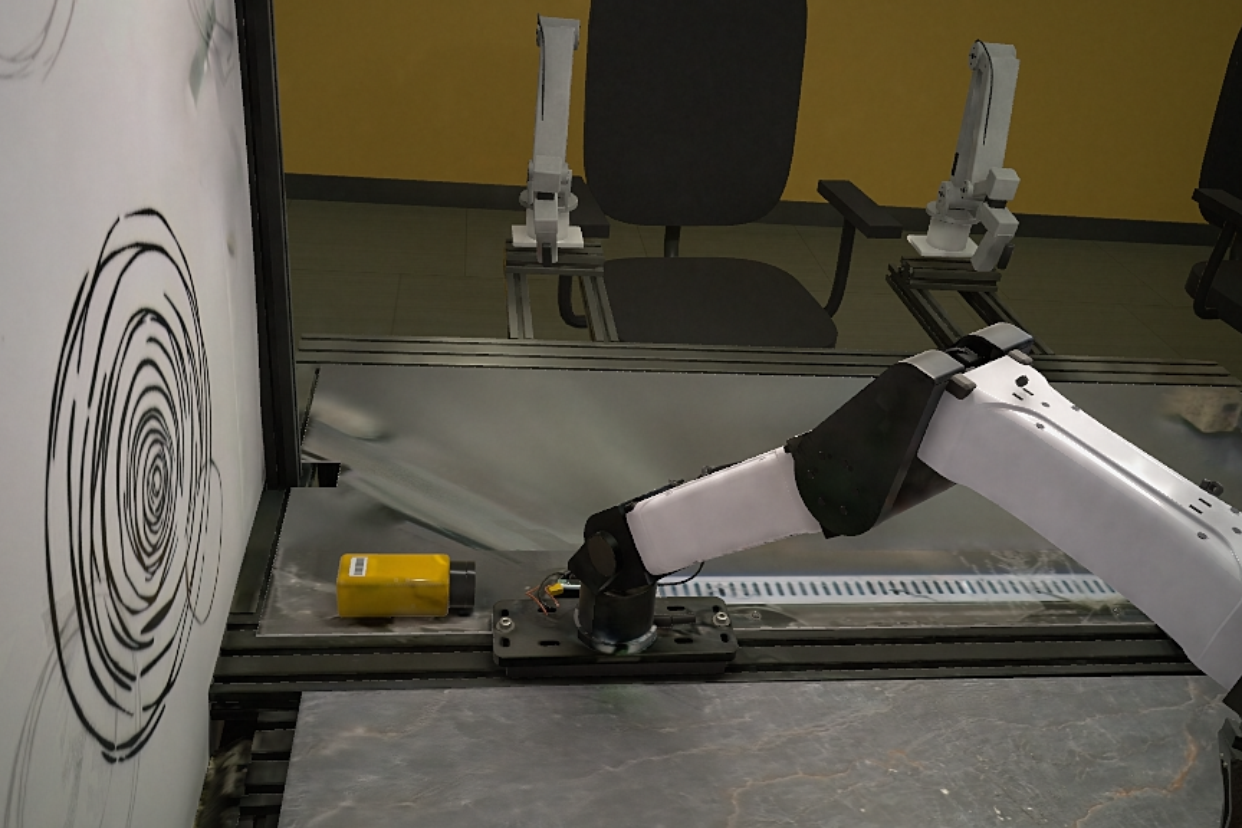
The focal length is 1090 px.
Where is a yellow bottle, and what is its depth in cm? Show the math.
Location: (393, 578)
Edges: (336, 585), (448, 585)
Apparent size = 448 - 336 = 112 px
Real size ≈ 9.0 cm
Distance = focal length · real size / apparent size = 1090 · 9.0 / 112 = 87.6 cm
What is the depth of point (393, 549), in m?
0.995
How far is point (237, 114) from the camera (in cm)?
85.8
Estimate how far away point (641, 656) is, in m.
0.883
